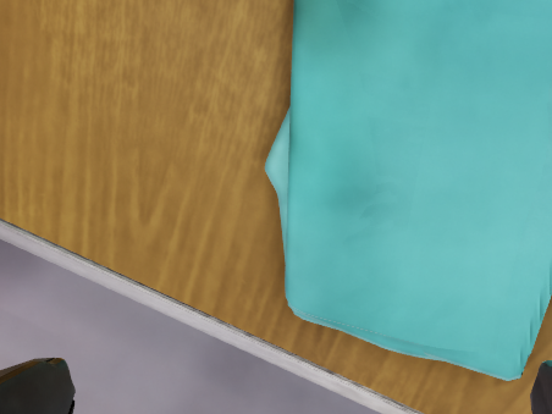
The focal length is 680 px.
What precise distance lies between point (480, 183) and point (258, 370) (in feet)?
0.609

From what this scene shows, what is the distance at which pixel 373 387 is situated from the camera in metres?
0.296

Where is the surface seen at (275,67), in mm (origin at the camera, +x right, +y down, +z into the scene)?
(0, -48, 236)

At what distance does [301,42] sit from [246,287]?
11.8cm

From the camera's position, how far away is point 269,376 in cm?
35.7

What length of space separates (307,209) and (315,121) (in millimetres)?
34

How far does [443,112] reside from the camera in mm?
207

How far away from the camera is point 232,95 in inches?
9.75

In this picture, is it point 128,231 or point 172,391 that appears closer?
point 128,231

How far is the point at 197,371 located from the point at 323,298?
116mm

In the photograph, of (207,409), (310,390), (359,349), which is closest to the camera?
(359,349)

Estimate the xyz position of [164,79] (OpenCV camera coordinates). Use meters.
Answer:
(-0.041, -0.047, 0.254)

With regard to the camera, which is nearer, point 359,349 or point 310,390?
point 359,349

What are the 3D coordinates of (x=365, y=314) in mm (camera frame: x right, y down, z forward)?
(34, 41, 256)

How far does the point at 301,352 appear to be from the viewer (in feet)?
0.983

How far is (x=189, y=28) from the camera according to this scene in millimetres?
240

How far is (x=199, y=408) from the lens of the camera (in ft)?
1.086

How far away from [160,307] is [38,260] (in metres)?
0.086

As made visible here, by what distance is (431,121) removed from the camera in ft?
0.687

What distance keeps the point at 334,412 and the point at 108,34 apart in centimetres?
21.5

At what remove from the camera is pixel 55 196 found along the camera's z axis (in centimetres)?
30.2

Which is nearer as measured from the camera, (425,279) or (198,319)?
(425,279)

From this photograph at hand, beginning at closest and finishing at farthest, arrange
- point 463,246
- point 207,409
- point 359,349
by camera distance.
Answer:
point 463,246
point 359,349
point 207,409
